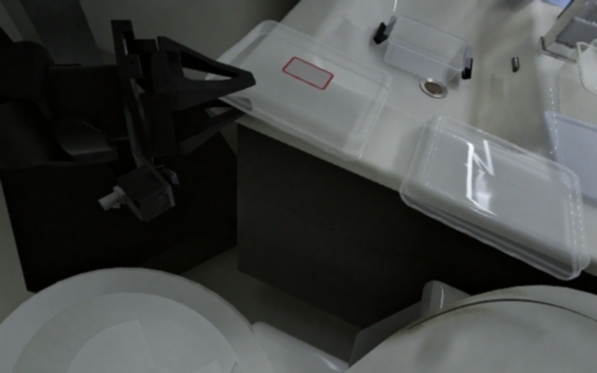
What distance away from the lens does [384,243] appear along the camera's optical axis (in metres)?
0.43

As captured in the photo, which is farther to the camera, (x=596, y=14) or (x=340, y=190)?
(x=596, y=14)

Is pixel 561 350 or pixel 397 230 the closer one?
pixel 561 350

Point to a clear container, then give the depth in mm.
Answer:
[431,58], 596 mm

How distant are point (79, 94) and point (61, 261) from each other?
731mm

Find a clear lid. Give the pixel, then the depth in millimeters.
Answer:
(347, 105), 284 millimeters

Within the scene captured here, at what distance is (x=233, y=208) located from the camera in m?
0.91

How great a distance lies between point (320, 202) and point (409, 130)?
0.15m

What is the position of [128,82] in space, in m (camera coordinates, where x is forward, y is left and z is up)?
(0.199, 0.110, 0.067)

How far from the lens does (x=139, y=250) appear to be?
2.609 feet

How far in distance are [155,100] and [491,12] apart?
803mm

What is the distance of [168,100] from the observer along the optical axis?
220mm

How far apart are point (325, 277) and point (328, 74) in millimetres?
420

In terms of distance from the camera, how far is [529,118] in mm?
437

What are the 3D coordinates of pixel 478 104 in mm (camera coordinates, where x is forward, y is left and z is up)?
(585, -343, 155)

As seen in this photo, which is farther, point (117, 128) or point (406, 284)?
point (406, 284)

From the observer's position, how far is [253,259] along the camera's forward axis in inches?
27.07

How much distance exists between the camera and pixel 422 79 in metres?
0.65

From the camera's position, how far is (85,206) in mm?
836
